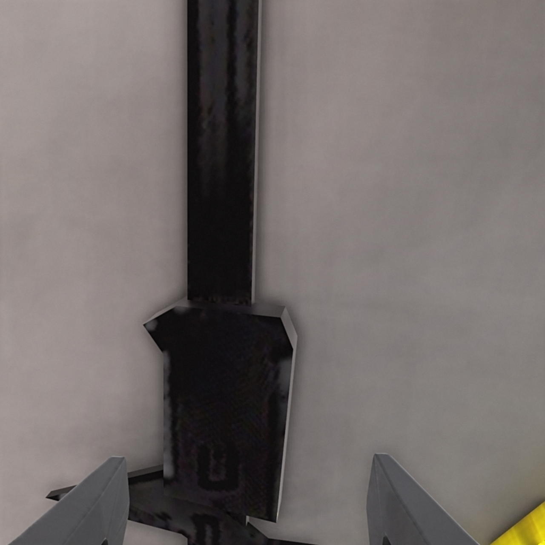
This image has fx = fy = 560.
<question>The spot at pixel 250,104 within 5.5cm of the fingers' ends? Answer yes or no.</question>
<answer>No.</answer>
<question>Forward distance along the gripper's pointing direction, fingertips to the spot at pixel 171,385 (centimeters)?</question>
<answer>2.3cm.</answer>
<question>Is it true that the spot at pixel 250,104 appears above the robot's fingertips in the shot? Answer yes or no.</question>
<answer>Yes.</answer>
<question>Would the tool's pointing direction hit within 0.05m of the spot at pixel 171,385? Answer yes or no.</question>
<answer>Yes.</answer>
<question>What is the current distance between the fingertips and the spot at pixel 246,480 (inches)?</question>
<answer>0.9in.</answer>
